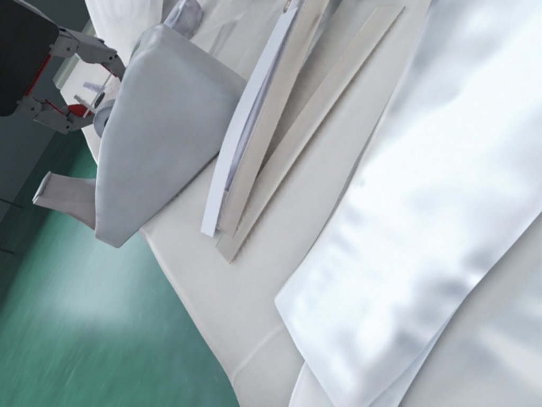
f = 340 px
(1) Range to the spot at (x=418, y=334)?
Solution: 11.5 centimetres
(2) How far is the beige flat strip at (x=273, y=166) from me, looking through this camera?
Solution: 23.2 centimetres
(3) The spot at (x=423, y=54) vs the grey tape dispenser at (x=172, y=147), which is nearer the lens?
Solution: the spot at (x=423, y=54)
(4) Please report the distance between the lens and the spot at (x=468, y=49).
Solution: 11.6 centimetres
(5) I'd like the distance from the camera to the spot at (x=238, y=80).
Solution: 30.9 centimetres
(6) Quick one: the spot at (x=48, y=194) or the spot at (x=277, y=306), which is farther out from the camera?
Solution: the spot at (x=48, y=194)
